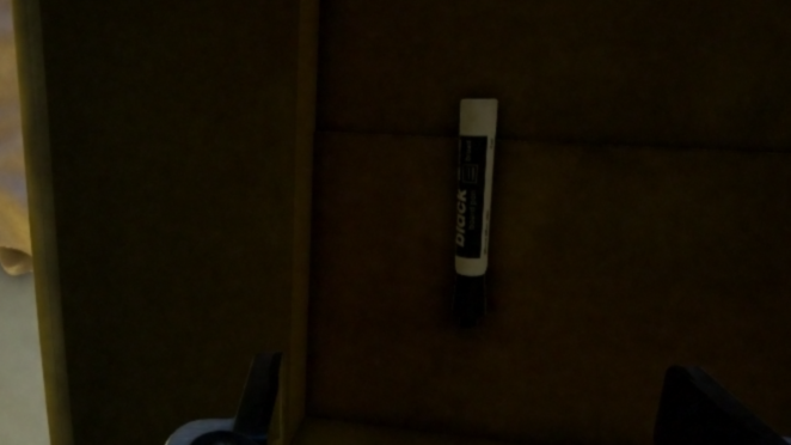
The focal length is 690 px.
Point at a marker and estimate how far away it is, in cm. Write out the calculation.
Pixel: (477, 172)
Edges: (472, 276), (478, 99)
Size in pixels = sqrt((478 - 472)**2 + (276 - 99)**2) = 177 px
Actual size ~ 9.1 cm
Depth = focal length * actual size / size in pixels = 690 * 9.1 / 177 = 35.5 cm
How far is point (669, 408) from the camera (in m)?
0.152
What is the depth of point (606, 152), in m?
0.354
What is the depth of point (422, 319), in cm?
39.9
